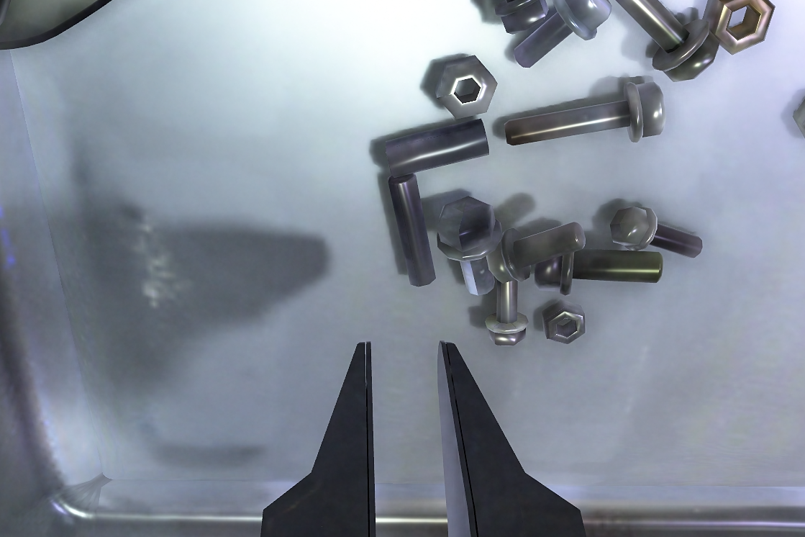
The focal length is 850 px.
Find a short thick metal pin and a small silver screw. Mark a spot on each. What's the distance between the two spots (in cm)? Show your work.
Short thick metal pin: pixel (474, 146), depth ~ 12.9 cm
Small silver screw: pixel (577, 16), depth ~ 11.6 cm
Gap in the image plane ~ 2.0 cm
Depth gap = 12.9 - 11.6 = 1.3 cm
Total distance = sqrt(gap in the image plane**2 + depth gap**2) = sqrt(2.0**2 + 1.3**2) = 2.4 cm
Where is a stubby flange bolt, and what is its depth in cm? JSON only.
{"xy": [470, 219], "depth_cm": 13.3}
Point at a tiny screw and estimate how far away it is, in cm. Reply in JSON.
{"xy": [675, 39], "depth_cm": 12.0}
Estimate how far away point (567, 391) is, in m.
0.161
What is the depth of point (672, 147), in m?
0.135
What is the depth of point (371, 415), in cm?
10.4
